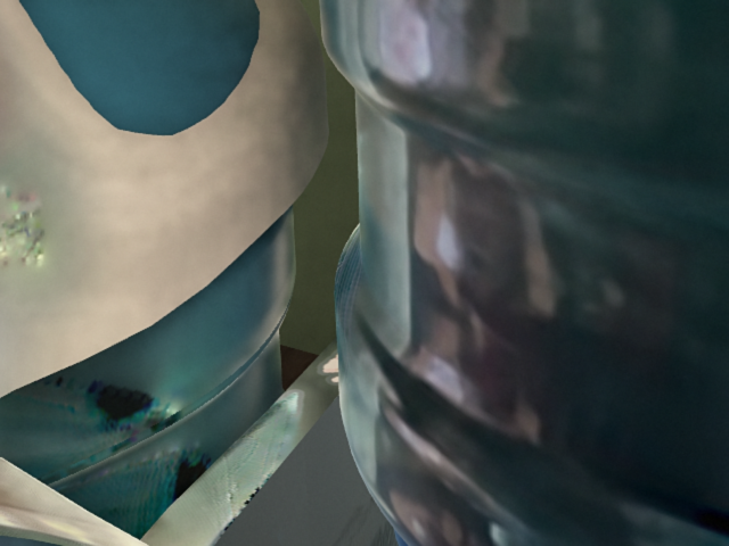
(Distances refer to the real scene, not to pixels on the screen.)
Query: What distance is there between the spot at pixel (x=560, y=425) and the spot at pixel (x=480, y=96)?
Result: About 65 millimeters
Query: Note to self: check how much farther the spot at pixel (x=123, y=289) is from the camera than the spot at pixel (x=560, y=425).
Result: About 57 millimeters
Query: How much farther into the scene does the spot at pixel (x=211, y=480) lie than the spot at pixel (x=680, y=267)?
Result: About 134 millimeters
